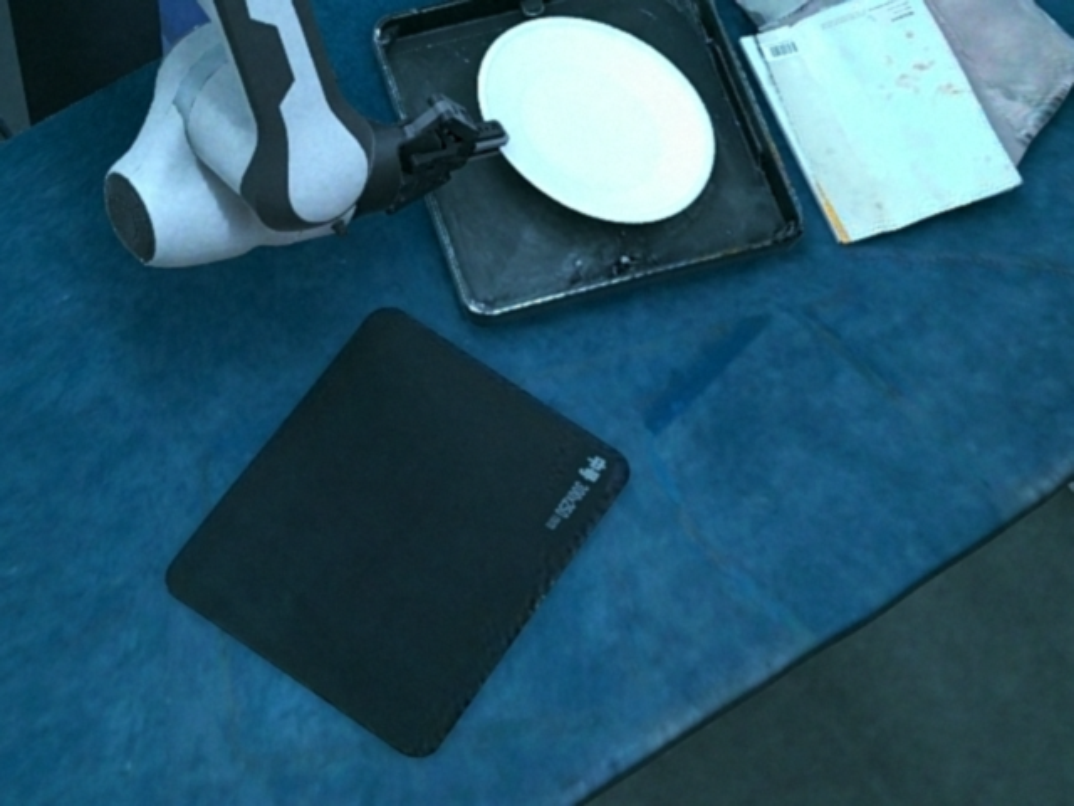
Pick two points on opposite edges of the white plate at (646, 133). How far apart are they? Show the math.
Actual span ~ 20.7 cm
Opposite edges: (490, 48), (701, 189)
Span in pixels = sqrt((701 - 490)**2 + (189 - 48)**2) = 254 px
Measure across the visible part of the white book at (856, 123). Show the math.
Actual span ~ 16.1 cm
Opposite edges: (793, 155), (963, 71)
Span in pixels = sqrt((963 - 793)**2 + (155 - 71)**2) = 190 px
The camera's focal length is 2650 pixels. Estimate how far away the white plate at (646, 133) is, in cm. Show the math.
Depth = focal length * actual span / span in pixels = 2650 * 20.7 / 254 = 216.0 cm
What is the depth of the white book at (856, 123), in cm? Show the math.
Depth = focal length * actual span / span in pixels = 2650 * 16.1 / 190 = 224.6 cm
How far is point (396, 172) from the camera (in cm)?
200.1
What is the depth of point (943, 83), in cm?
221.2
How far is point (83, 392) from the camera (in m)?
2.071
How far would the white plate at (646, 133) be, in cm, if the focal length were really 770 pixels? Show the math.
Depth = focal length * actual span / span in pixels = 770 * 20.7 / 254 = 62.8 cm
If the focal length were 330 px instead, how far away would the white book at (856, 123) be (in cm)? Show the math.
Depth = focal length * actual span / span in pixels = 330 * 16.1 / 190 = 28.0 cm
